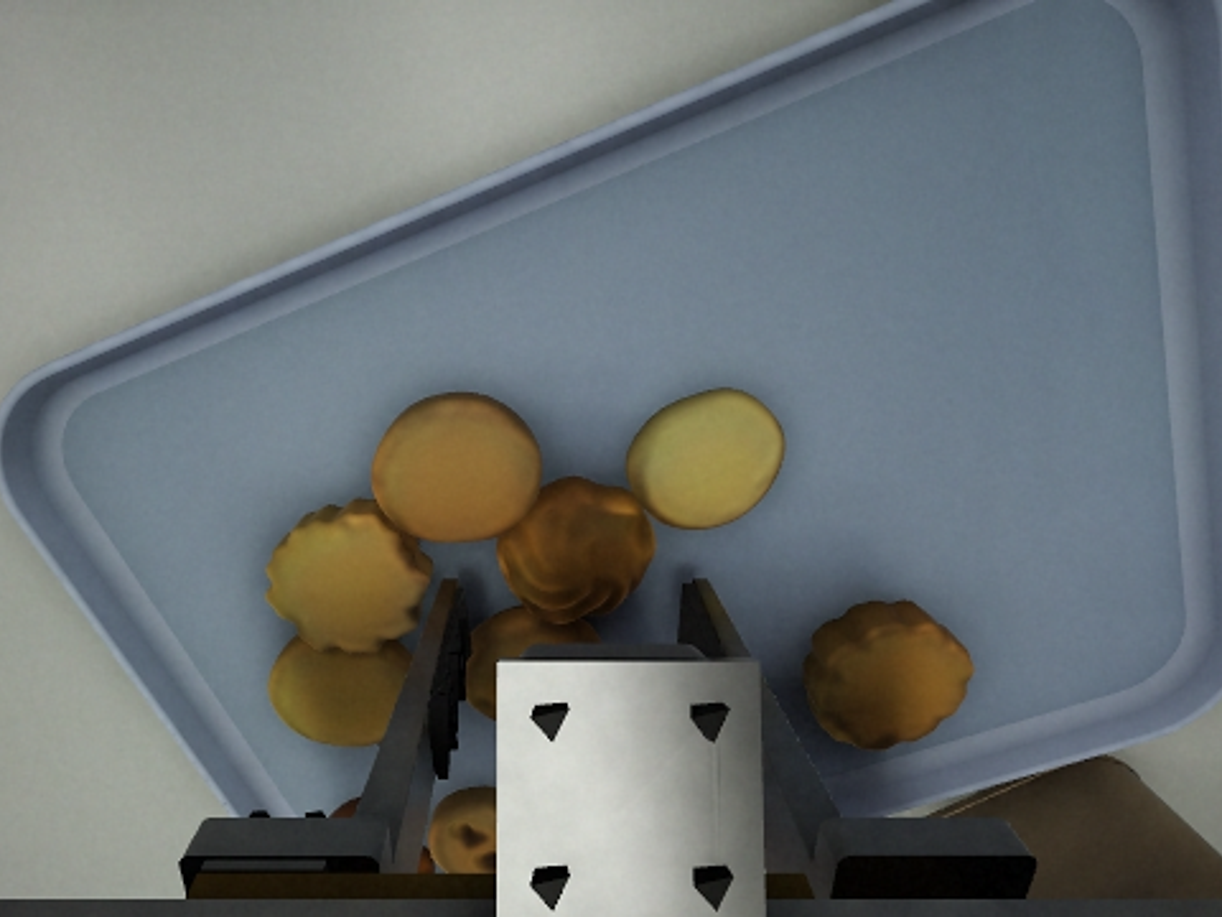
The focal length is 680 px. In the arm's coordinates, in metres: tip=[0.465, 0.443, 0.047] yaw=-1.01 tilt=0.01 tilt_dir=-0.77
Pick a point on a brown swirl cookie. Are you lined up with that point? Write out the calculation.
Brown swirl cookie: at (579, 574)
Spot straight below the gripper: (573, 598)
Offset right in the image ≈ 0.002 m
Offset up in the image ≈ 0.008 m
Image right, in the arm's axes = (cos(yaw), sin(yaw)) = (cos(-1.01), sin(-1.01)) = (0.532, -0.847)
Image up, in the arm's axes = (-sin(yaw), cos(yaw)) = (0.847, 0.532)
Move = offset right * image right + offset up * image up = 0.002 * (0.532, -0.847) + 0.008 * (0.847, 0.532) = (0.008, 0.003) m
Target = tip + move = (0.465, 0.443) + (0.008, 0.003) = (0.473, 0.446) m
Distance to move = sqrt(0.008^2 + 0.003^2) = 0.009 m
Lined up (within 0.02 m)? 0.009 < 0.02, so yes
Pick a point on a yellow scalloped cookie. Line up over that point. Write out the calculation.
Yellow scalloped cookie: at (372, 566)
Spot straight below the gripper: (573, 598)
Offset right in the image ≈ -0.053 m
Offset up in the image ≈ 0.011 m
Image right, in the arm's axes = (cos(yaw), sin(yaw)) = (cos(-1.01), sin(-1.01)) = (0.532, -0.847)
Image up, in the arm's axes = (-sin(yaw), cos(yaw)) = (0.847, 0.532)
Move = offset right * image right + offset up * image up = -0.053 * (0.532, -0.847) + 0.011 * (0.847, 0.532) = (-0.019, 0.051) m
Target = tip + move = (0.465, 0.443) + (-0.019, 0.051) = (0.446, 0.494) m
Distance to move = sqrt((-0.019)^2 + 0.051^2) = 0.054 m
Already lined up (within 0.02 m)? 0.054 >= 0.02, so no
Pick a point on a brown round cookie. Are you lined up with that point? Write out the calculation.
Brown round cookie: at (467, 464)
Spot straight below the gripper: (573, 598)
Offset right in the image ≈ -0.028 m
Offset up in the image ≈ 0.039 m
Image right, in the arm's axes = (cos(yaw), sin(yaw)) = (cos(-1.01), sin(-1.01)) = (0.532, -0.847)
Image up, in the arm's axes = (-sin(yaw), cos(yaw)) = (0.847, 0.532)
Move = offset right * image right + offset up * image up = -0.028 * (0.532, -0.847) + 0.039 * (0.847, 0.532) = (0.018, 0.044) m
Target = tip + move = (0.465, 0.443) + (0.018, 0.044) = (0.483, 0.487) m
Distance to move = sqrt(0.018^2 + 0.044^2) = 0.048 m
Lined up (within 0.02 m)? 0.048 >= 0.02, so no
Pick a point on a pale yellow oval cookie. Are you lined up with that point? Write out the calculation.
Pale yellow oval cookie: at (670, 477)
Spot straight below the gripper: (573, 598)
Offset right in the image ≈ 0.026 m
Offset up in the image ≈ 0.033 m
Image right, in the arm's axes = (cos(yaw), sin(yaw)) = (cos(-1.01), sin(-1.01)) = (0.532, -0.847)
Image up, in the arm's axes = (-sin(yaw), cos(yaw)) = (0.847, 0.532)
Move = offset right * image right + offset up * image up = 0.026 * (0.532, -0.847) + 0.033 * (0.847, 0.532) = (0.042, -0.004) m
Target = tip + move = (0.465, 0.443) + (0.042, -0.004) = (0.507, 0.439) m
Distance to move = sqrt(0.042^2 + (-0.004)^2) = 0.042 m
Lined up (within 0.02 m)? 0.042 >= 0.02, so no
